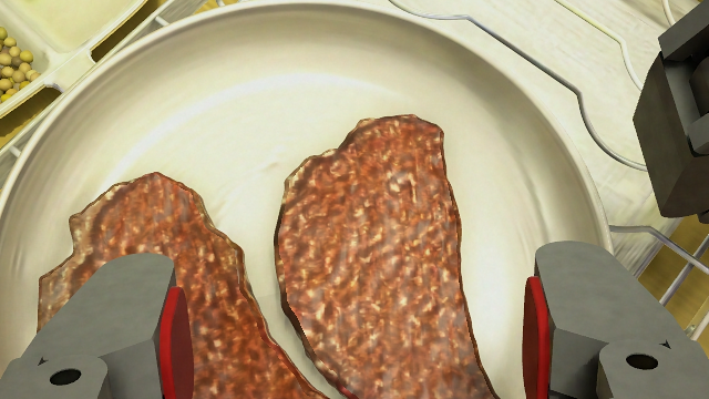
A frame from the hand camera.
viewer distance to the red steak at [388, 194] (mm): 304
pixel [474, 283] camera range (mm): 306
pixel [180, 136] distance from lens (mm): 327
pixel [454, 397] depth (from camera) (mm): 274
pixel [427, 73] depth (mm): 329
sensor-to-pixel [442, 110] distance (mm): 330
